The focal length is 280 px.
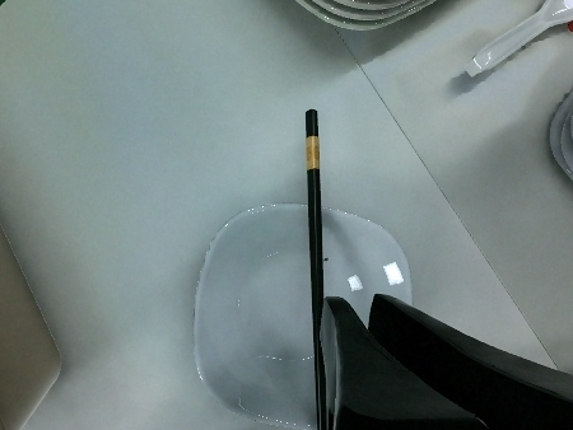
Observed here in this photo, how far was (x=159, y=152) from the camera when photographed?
192 millimetres

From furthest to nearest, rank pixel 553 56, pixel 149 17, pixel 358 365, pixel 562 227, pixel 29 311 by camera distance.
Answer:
pixel 553 56, pixel 562 227, pixel 149 17, pixel 29 311, pixel 358 365

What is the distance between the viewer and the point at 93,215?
17.7cm

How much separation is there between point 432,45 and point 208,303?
9.91 inches

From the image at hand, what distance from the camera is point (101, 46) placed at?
196 millimetres

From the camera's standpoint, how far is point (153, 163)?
19.0 cm

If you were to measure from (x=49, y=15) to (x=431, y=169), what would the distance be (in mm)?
304

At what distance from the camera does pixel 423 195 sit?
22.3 cm

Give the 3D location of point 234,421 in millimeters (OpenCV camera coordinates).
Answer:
(-35, 136, 175)

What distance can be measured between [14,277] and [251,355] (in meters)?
0.15

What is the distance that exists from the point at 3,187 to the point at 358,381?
0.799ft

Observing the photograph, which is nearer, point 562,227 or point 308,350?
point 308,350

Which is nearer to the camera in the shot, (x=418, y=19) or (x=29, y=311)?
(x=29, y=311)

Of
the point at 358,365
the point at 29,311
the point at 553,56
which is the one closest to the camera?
the point at 358,365

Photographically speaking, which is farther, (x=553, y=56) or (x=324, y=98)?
(x=553, y=56)

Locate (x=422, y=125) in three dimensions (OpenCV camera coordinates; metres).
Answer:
(0.096, -0.065, 0.231)

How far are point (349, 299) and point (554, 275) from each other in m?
0.15

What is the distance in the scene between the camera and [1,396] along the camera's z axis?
100 mm

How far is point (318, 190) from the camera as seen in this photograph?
0.17 meters

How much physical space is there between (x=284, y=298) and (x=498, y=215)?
0.17 metres

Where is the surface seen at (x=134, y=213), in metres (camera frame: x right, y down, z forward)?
(-0.107, -0.001, 0.182)

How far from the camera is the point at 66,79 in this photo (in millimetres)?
188

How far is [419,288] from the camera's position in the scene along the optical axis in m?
0.21
